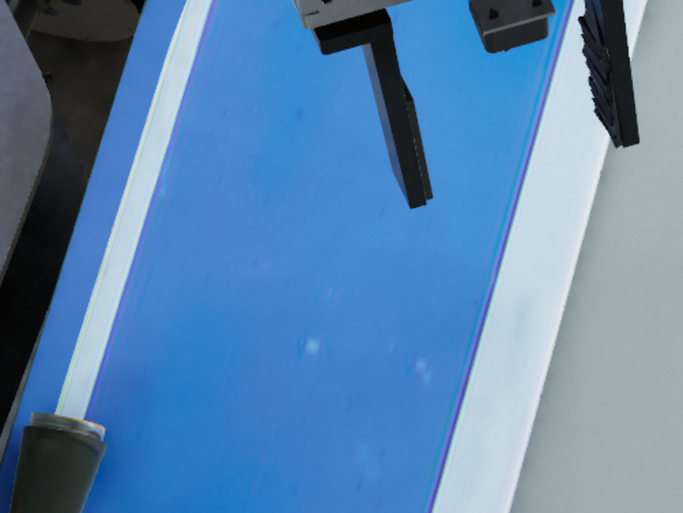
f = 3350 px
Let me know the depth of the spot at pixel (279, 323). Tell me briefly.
1.35 m or so.
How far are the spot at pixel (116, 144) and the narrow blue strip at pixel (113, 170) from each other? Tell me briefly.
0.01 m
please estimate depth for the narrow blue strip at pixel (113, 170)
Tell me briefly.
Roughly 1.37 m.
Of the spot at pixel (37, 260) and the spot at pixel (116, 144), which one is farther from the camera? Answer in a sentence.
The more distant is the spot at pixel (37, 260).
